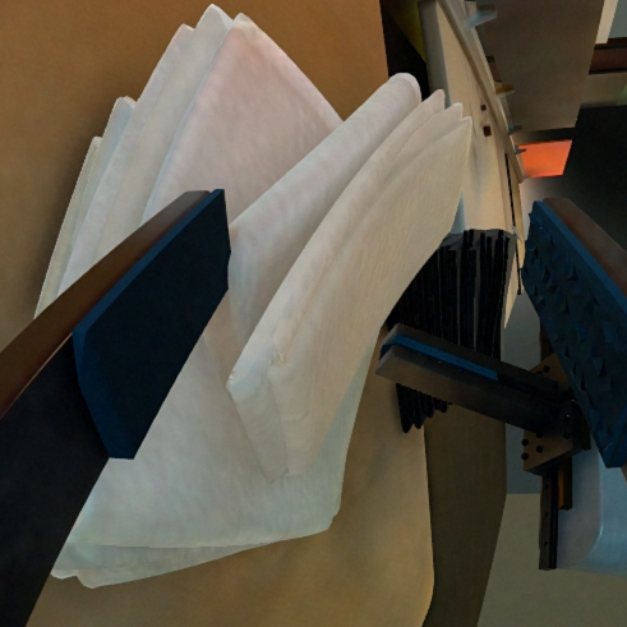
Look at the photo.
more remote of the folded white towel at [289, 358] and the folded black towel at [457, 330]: The folded black towel.
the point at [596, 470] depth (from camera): 18.5 centimetres.
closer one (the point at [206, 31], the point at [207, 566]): The point at [206, 31].
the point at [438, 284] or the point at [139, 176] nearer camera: The point at [139, 176].
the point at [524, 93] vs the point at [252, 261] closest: The point at [252, 261].
